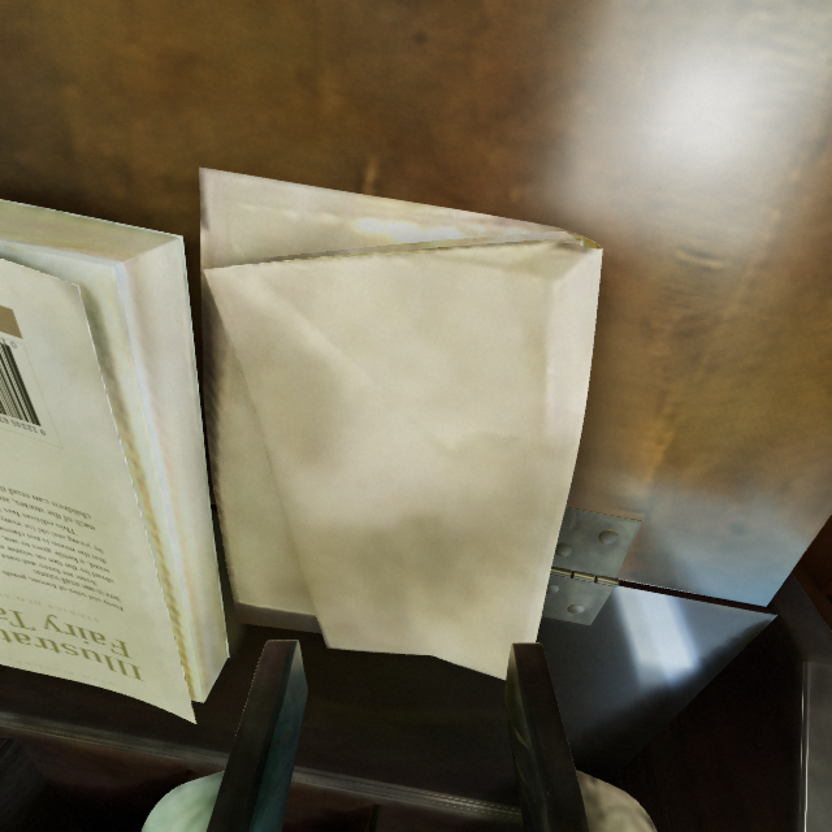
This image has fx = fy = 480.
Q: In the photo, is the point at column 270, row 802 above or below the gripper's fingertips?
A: Below.
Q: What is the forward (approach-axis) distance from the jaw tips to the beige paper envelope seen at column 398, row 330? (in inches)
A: 1.8 in.
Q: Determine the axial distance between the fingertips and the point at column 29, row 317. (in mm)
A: 28 mm.
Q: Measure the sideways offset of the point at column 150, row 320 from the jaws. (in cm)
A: Left 6.2 cm.
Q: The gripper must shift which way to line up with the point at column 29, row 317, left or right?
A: Left.
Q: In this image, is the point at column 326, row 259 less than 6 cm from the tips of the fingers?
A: No.
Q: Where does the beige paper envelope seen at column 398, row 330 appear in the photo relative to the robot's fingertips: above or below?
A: Above.
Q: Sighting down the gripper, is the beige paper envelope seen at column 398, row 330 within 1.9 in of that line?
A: No.
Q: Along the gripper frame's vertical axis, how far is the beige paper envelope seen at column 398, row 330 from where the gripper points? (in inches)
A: Up 2.5 in.
